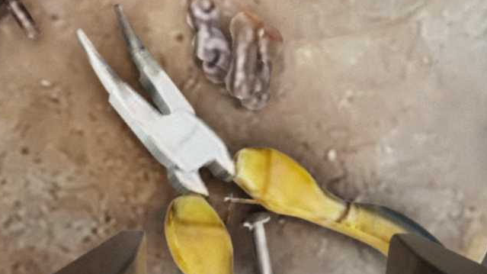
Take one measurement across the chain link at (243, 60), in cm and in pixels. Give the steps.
True size ~ 2.1 cm
Endpoints: (240, 99), (247, 10)
Size in pixels = sqrt((247 - 240)**2 + (99 - 10)**2) = 89 px
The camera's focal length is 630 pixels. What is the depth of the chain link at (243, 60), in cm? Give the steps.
Distance = focal length * true size / size in pixels = 630 * 2.1 / 89 = 14.9 cm
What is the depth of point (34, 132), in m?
0.156
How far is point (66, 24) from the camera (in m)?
0.154
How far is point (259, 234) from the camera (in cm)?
16.0
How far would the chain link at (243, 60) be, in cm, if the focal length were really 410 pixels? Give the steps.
Distance = focal length * true size / size in pixels = 410 * 2.1 / 89 = 9.7 cm
